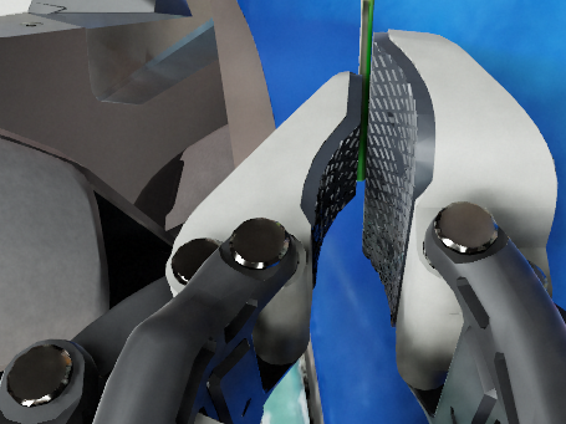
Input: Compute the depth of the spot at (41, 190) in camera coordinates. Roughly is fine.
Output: 0.46 m
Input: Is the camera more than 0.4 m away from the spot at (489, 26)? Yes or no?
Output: no
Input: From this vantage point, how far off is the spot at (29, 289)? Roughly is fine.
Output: 0.43 m
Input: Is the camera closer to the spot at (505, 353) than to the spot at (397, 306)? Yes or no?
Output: yes
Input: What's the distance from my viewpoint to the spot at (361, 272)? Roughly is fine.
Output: 0.19 m
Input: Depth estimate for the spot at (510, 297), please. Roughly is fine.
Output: 0.07 m
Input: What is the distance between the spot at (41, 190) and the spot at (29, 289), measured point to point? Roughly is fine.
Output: 0.07 m
